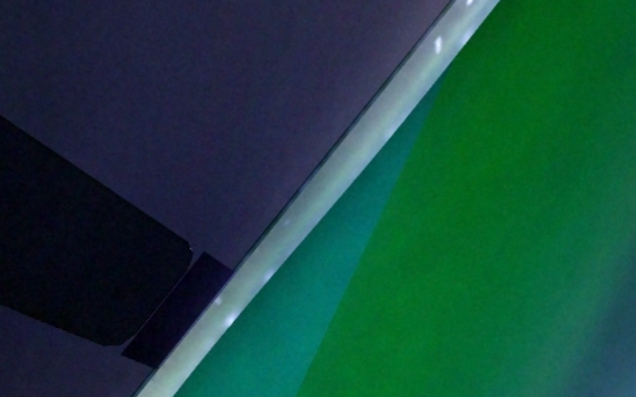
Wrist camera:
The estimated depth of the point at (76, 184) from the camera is 110 mm.
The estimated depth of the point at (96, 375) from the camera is 133 mm.
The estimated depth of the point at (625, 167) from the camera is 253 mm.
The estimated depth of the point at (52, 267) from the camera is 114 mm.
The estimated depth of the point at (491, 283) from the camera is 232 mm.
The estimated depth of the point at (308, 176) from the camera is 149 mm.
